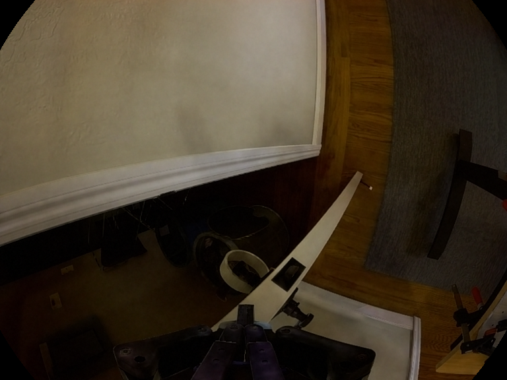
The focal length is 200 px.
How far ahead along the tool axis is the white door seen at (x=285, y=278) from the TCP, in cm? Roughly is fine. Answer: 8 centimeters
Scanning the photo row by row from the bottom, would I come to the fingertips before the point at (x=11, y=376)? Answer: no
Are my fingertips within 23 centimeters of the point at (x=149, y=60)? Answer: no
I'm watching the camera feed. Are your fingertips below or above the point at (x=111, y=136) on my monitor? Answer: below
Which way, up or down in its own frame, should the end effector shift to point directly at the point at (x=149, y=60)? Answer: up
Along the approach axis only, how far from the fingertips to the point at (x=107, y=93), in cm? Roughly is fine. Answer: 4 centimeters
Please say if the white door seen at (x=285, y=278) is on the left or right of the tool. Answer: right
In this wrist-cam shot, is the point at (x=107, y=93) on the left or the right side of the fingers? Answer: left
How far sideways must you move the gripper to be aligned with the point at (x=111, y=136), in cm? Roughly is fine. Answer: left by 21 centimeters
